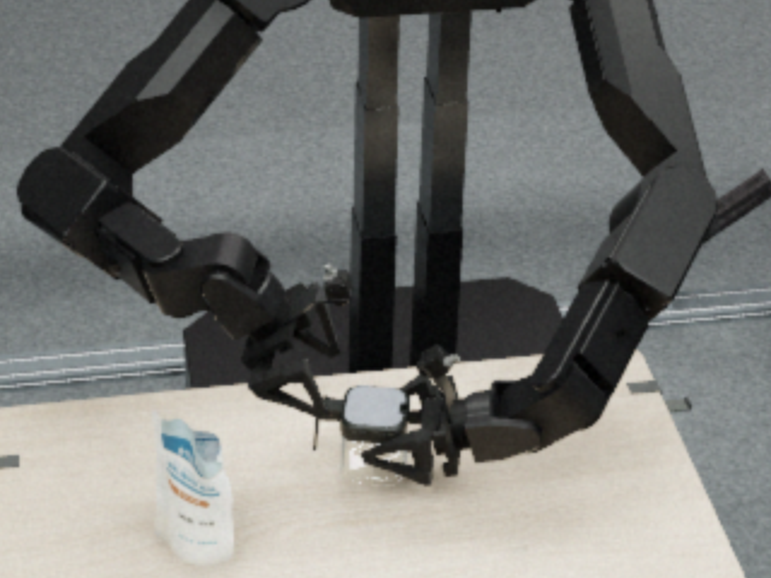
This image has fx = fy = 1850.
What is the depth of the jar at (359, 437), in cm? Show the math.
Real span: about 10.9 cm
Edges: (356, 483), (364, 385)
Span in the image = sqrt((364 - 356)^2 + (483 - 385)^2) = 98 px
Depth = focal length * real span / span in the image = 1850 * 10.9 / 98 = 205.8 cm
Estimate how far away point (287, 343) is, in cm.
193.1
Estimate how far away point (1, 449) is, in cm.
212.0
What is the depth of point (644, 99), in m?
2.133
